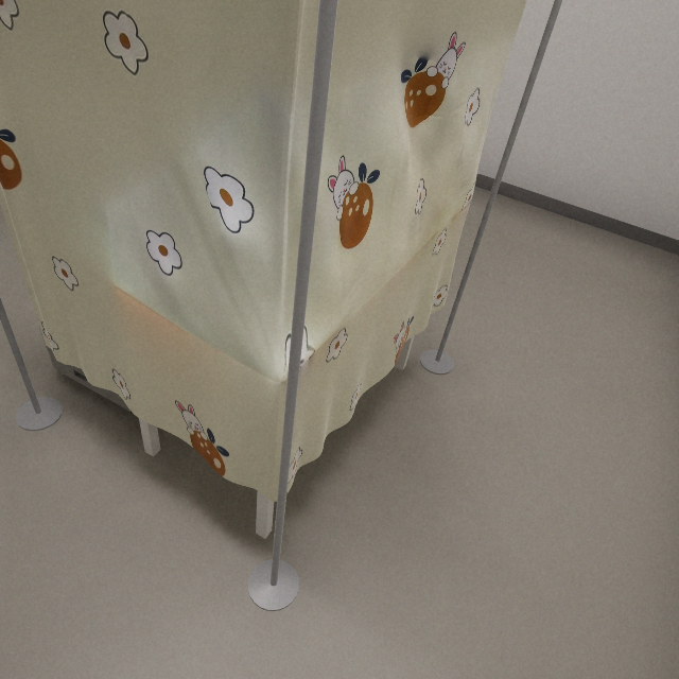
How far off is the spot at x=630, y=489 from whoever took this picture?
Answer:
1.92 meters
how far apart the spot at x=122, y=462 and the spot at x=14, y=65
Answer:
1.16 meters
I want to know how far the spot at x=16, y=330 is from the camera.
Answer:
2.12 meters
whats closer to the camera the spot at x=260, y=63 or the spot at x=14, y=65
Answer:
the spot at x=260, y=63
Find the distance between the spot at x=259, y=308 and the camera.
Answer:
1.04 meters
